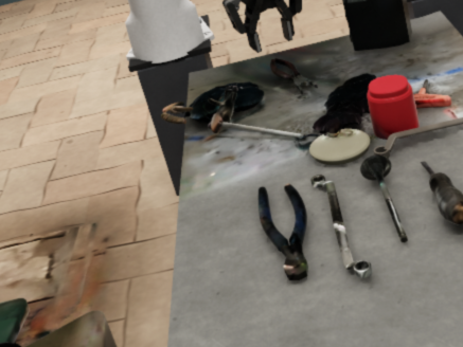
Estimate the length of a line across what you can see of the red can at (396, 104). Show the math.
True size ≈ 6.2 cm
Edge pixels: (369, 111), (415, 101)
Size in the image = √((415 − 369)² + (111 − 101)²) = 47 px
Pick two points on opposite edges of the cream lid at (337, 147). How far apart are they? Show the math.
True size ≈ 8.2 cm
Edge pixels: (311, 154), (369, 139)
Size in the image = √((369 − 311)² + (154 − 139)²) = 60 px
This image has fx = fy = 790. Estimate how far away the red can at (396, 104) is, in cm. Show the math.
Distance from the camera = focal length × true size / size in the image = 790 × 6.2 / 47 = 104.2 cm
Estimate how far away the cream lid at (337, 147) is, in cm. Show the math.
Distance from the camera = focal length × true size / size in the image = 790 × 8.2 / 60 = 108.0 cm
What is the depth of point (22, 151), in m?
2.07
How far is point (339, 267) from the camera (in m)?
0.87
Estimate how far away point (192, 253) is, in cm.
96.4
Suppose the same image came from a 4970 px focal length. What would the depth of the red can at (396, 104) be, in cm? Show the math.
Distance from the camera = focal length × true size / size in the image = 4970 × 6.2 / 47 = 655.6 cm
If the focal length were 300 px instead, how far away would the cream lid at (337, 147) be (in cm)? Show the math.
Distance from the camera = focal length × true size / size in the image = 300 × 8.2 / 60 = 41.0 cm
